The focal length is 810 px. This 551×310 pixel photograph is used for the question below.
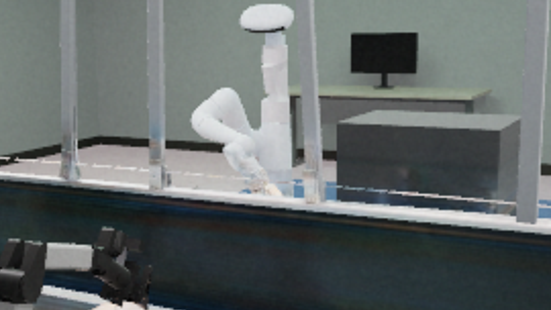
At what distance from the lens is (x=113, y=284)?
77.52 inches

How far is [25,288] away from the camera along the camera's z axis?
161.9cm

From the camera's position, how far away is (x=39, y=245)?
5.429 feet

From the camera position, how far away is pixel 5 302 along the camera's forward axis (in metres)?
1.63

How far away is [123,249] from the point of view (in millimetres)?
1970

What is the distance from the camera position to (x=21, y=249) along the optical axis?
1.69 metres

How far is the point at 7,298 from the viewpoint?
1.66 metres

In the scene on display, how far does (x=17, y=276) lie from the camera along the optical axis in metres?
1.63

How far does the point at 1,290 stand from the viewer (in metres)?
1.64
